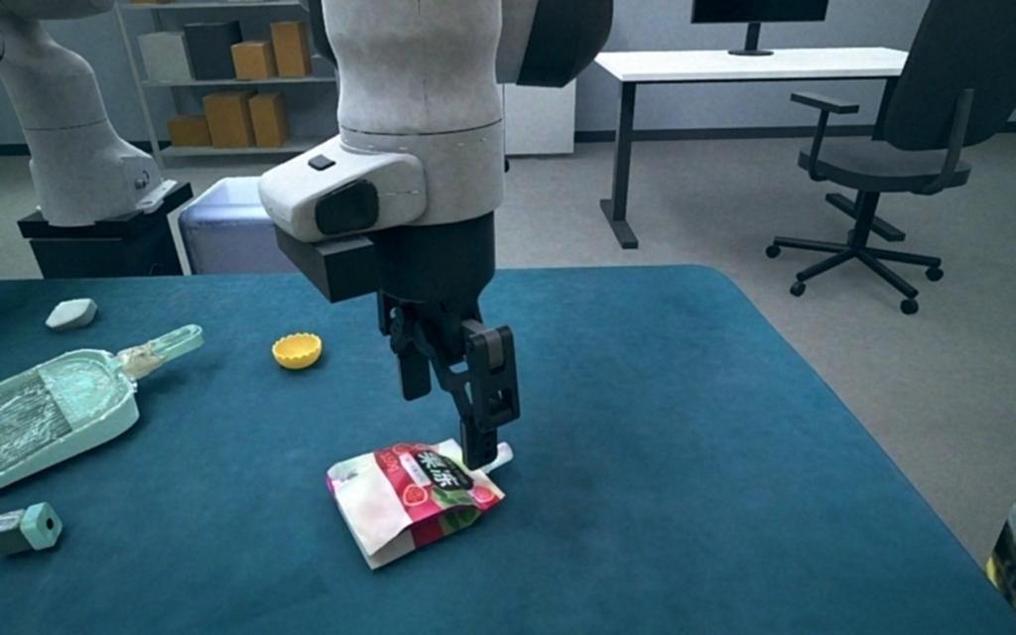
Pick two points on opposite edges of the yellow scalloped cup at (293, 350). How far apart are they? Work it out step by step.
Physical span ≈ 4.8 cm
Opposite edges: (273, 350), (320, 350)
Span in pixels = 320 - 273 = 47 px
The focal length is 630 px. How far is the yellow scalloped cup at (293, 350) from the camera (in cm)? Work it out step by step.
Distance = focal length × physical span / span in pixels = 630 × 4.8 / 47 = 64.3 cm
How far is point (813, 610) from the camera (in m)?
0.389
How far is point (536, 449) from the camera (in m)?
0.523
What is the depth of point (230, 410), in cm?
57.6
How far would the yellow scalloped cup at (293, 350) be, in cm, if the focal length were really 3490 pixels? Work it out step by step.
Distance = focal length × physical span / span in pixels = 3490 × 4.8 / 47 = 356.4 cm
